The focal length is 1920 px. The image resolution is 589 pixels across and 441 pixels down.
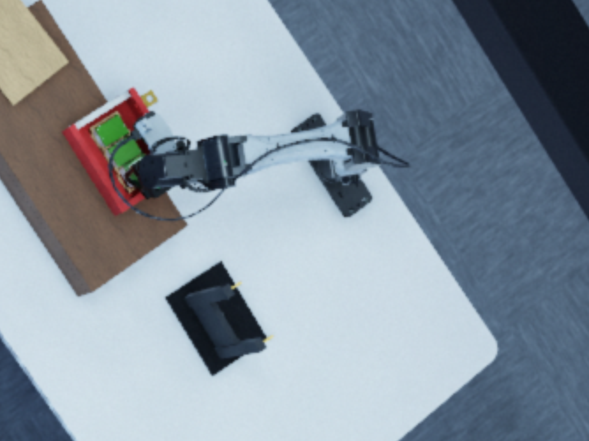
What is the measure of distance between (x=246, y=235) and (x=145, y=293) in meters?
0.23

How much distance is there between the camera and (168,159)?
3.17 m

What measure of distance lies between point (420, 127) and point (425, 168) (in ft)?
0.32

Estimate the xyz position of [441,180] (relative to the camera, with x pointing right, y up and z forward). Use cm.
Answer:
(35.1, 9.5, 461.8)

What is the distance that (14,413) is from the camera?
412.9 cm

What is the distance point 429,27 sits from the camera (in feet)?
15.28

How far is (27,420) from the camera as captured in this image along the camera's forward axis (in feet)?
13.58

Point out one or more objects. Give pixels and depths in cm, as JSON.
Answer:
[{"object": "black stand", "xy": [216, 327], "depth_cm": 347.4}, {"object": "case", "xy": [41, 175], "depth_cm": 335.2}]

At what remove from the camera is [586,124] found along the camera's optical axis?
1486 millimetres

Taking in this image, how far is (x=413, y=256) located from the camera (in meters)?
3.73

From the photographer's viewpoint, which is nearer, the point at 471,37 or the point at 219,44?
the point at 219,44

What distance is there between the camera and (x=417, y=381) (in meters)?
3.69

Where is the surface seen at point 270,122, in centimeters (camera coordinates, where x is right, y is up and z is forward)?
(-4.5, 18.5, 364.0)

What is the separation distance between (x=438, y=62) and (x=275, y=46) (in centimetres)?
106.3

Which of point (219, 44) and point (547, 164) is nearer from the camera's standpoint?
point (219, 44)

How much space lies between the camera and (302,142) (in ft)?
10.45

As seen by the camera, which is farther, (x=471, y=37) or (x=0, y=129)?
(x=471, y=37)

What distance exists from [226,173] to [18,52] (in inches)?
18.50
